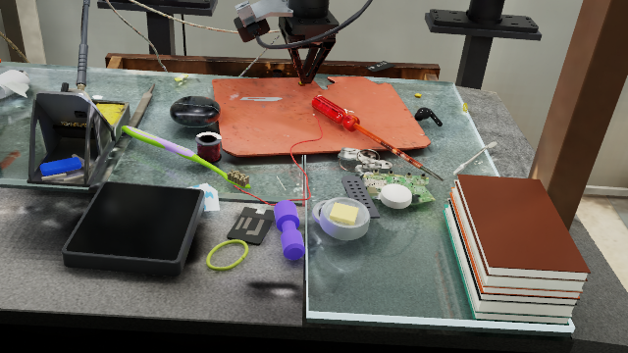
Operator: depth check: the black square slab located at [172, 213] beyond the red screwdriver located at [335, 109]?
Robot: Nope.
Operator: Which is the more distant of the soldering iron stand located at [78, 132] and the notebook located at [479, 305]? Tell me briefly.
Robot: The soldering iron stand, by depth.
Operator: Depth to pixel [586, 142], please. Answer in a sentence.
Robot: That's 0.628 m.
Operator: From the camera, how far is pixel [595, 226]? Tell me briefly.
Robot: Approximately 2.066 m.
Operator: depth of pixel [552, 188] relative to pixel [566, 335], how much more
Tell me briefly.
Robot: 0.092 m, approximately.
Operator: If I'm looking through this camera, how far away is pixel [512, 288]? Tell me briefly.
Robot: Approximately 0.537 m.
Operator: dist the soldering iron stand located at [78, 132] to pixel [549, 294]? Tell me briefly.
Robot: About 0.538 m.
